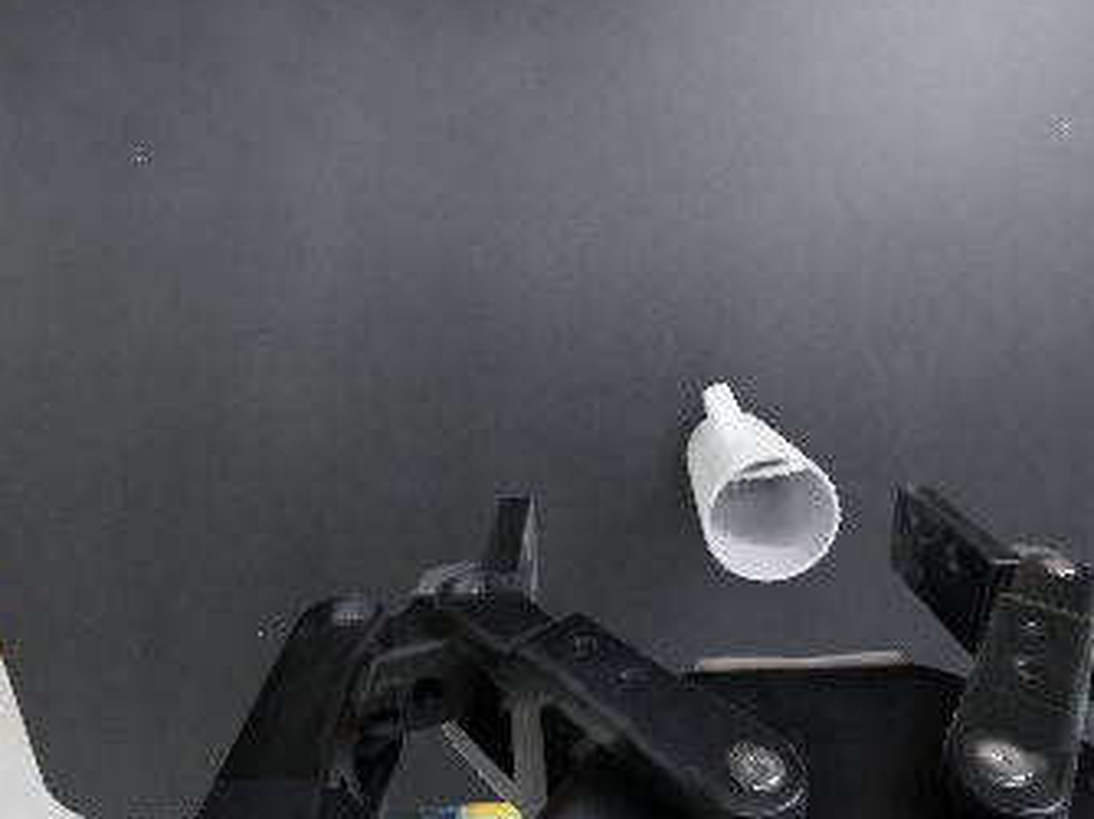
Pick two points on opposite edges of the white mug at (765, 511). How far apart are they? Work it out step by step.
Physical size ≈ 13.0 cm
Opposite edges: (691, 437), (815, 561)
Apparent size = sqrt((815 - 691)^2 + (561 - 437)^2) = 175 px
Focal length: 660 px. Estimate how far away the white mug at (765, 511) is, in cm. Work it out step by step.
Depth = focal length * physical size / apparent size = 660 * 13.0 / 175 = 49.0 cm
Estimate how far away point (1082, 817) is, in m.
0.07
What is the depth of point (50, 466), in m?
0.53
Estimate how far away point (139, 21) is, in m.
0.45
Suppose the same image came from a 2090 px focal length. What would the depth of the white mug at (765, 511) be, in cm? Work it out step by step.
Depth = focal length * physical size / apparent size = 2090 * 13.0 / 175 = 155.3 cm
